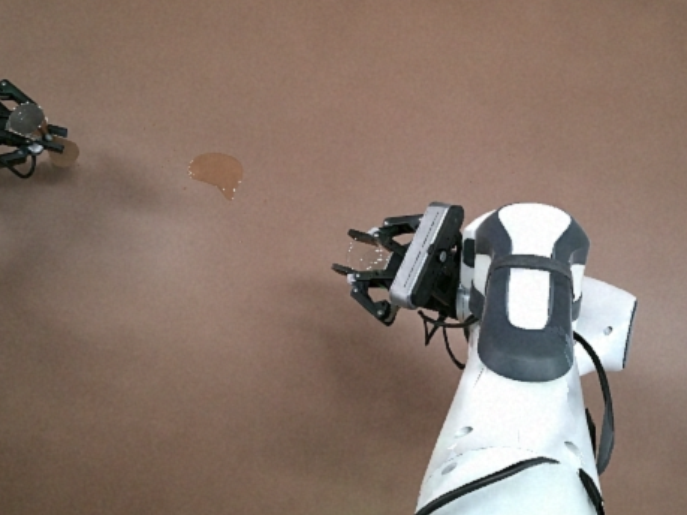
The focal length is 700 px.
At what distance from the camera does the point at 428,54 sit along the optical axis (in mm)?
1155

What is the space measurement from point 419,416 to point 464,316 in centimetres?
33.4

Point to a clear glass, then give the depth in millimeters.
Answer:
(364, 246), 864 millimeters

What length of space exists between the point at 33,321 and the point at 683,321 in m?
0.985

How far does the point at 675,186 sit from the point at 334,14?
62.7 centimetres

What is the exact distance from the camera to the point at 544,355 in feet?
1.402

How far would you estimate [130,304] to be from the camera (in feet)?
3.589

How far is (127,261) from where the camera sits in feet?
3.645

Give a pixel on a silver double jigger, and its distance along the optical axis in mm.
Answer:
(26, 122), 1002 mm

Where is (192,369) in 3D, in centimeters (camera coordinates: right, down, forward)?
(-22.5, 16.7, 106.3)

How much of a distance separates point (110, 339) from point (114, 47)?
494 millimetres

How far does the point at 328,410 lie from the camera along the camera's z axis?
1032 millimetres

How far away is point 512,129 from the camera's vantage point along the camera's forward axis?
1.112 m

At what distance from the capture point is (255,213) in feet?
3.652

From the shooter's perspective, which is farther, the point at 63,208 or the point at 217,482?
the point at 63,208

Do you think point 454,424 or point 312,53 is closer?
point 454,424

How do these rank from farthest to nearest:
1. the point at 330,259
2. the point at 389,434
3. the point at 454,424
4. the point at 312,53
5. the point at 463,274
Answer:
the point at 312,53 → the point at 330,259 → the point at 389,434 → the point at 463,274 → the point at 454,424

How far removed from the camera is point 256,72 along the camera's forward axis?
3.843ft

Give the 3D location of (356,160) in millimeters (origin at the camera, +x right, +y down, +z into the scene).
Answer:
(22, -155, 1121)
